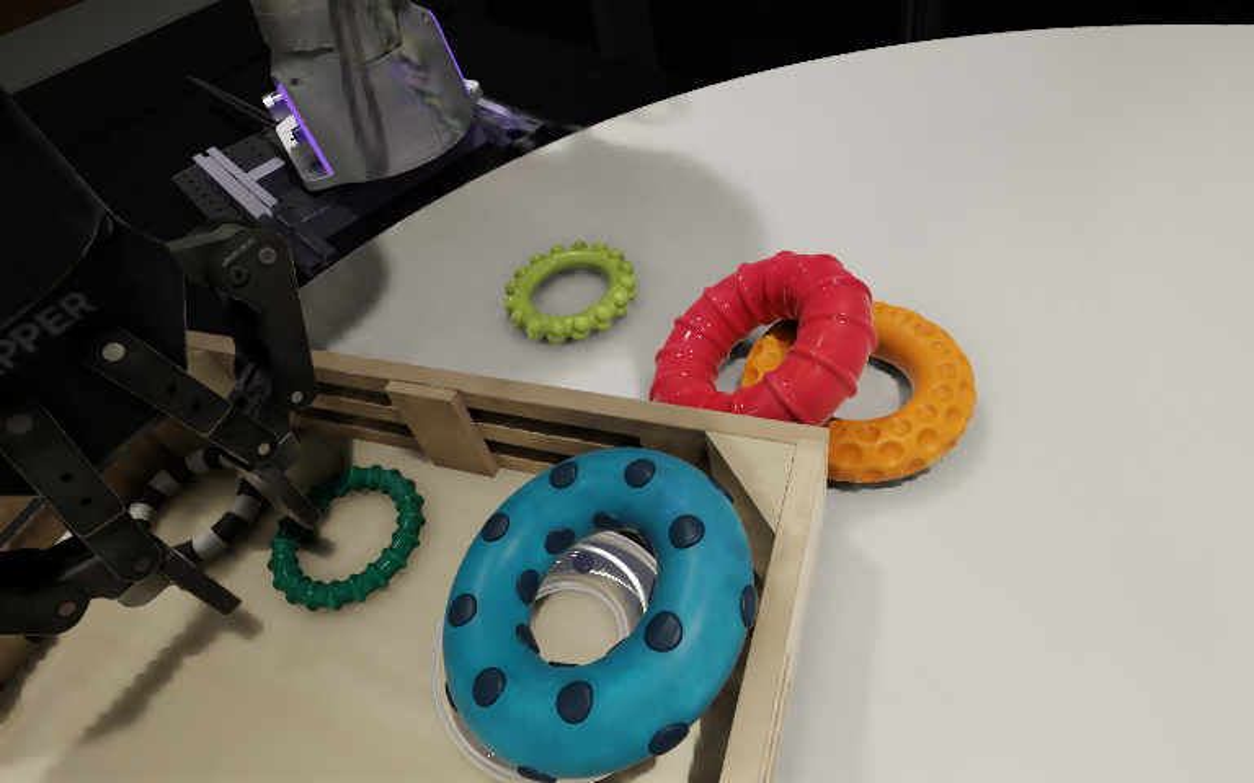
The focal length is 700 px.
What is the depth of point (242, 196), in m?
0.674
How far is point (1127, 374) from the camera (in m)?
0.275
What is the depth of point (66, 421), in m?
0.179
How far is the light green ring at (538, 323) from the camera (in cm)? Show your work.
Actual size ~ 6.7 cm
Edges: (511, 317), (633, 264)
Size in pixels = sqrt((633 - 511)**2 + (317 - 264)**2) = 133 px
Depth = focal length * actual size / size in pixels = 700 * 6.7 / 133 = 35.3 cm
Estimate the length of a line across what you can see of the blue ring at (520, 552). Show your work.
Actual size ~ 9.2 cm
Edges: (493, 753), (703, 473)
Size in pixels = sqrt((703 - 493)**2 + (753 - 473)**2) = 350 px
